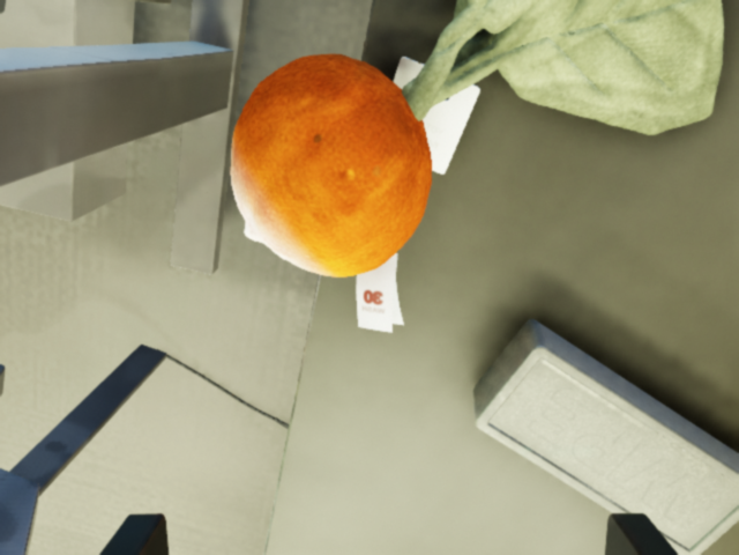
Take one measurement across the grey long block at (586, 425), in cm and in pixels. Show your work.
Actual size ~ 12.9 cm
Edge pixels: (492, 364), (735, 523)
Size in the image = sqrt((735 - 492)**2 + (523 - 364)**2) = 290 px
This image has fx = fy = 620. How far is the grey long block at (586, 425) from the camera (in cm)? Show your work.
Depth = focal length * actual size / size in the image = 620 * 12.9 / 290 = 27.6 cm
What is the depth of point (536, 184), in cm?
26.7
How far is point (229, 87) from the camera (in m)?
0.870
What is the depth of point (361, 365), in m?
0.310
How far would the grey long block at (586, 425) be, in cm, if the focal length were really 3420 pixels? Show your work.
Depth = focal length * actual size / size in the image = 3420 * 12.9 / 290 = 152.1 cm
